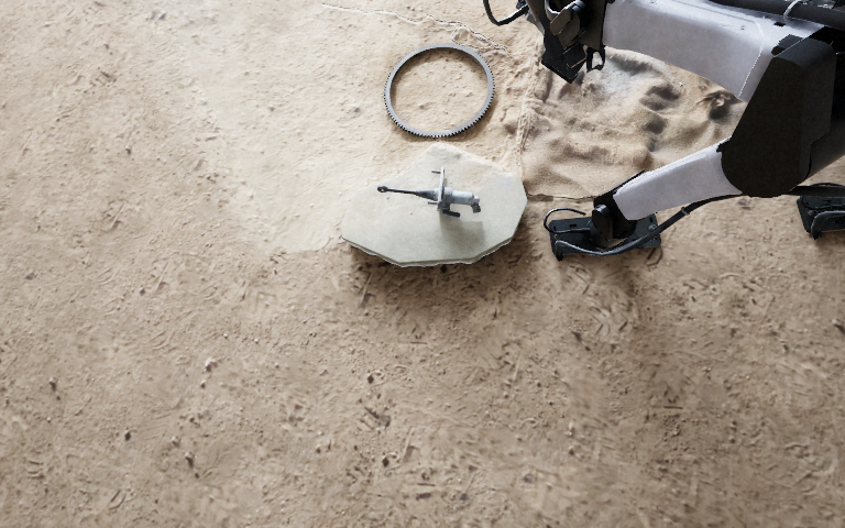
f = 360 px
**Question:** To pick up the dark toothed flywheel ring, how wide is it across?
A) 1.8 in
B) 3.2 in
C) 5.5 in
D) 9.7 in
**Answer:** D)

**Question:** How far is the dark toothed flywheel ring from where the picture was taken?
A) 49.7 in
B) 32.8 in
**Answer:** B)

